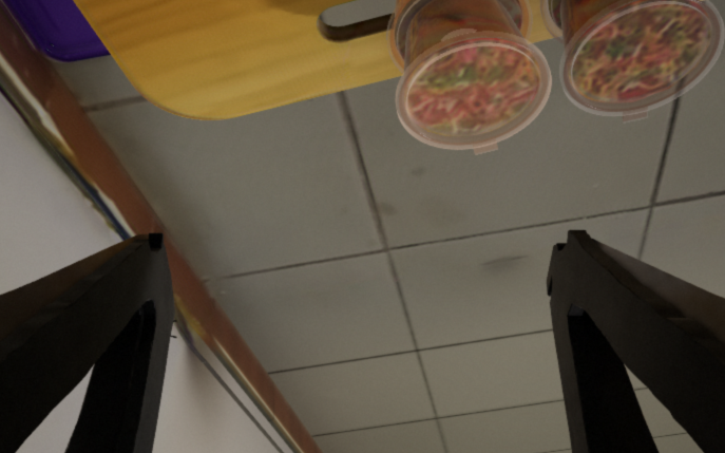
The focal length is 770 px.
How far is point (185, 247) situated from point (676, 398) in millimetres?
807

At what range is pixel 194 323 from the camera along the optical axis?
2.874 feet

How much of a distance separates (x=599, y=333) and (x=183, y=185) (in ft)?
2.23

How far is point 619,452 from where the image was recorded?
11.0 cm

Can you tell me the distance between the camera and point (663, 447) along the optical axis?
1.66 metres

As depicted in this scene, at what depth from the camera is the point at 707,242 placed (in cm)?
94.3

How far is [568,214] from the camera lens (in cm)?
86.5

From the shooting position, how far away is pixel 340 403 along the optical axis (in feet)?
4.22

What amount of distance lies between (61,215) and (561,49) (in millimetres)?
434

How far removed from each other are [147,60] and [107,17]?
2.6 cm

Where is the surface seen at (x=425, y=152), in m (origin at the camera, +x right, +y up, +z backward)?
(0.062, 0.072, -0.751)

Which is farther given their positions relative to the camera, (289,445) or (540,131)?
(289,445)

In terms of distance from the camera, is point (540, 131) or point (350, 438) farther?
point (350, 438)

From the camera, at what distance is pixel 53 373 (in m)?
0.08

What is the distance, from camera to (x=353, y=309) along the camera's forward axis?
101.2 cm

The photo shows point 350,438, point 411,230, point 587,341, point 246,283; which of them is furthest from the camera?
point 350,438

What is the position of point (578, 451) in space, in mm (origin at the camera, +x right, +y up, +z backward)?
(32, -33, -114)
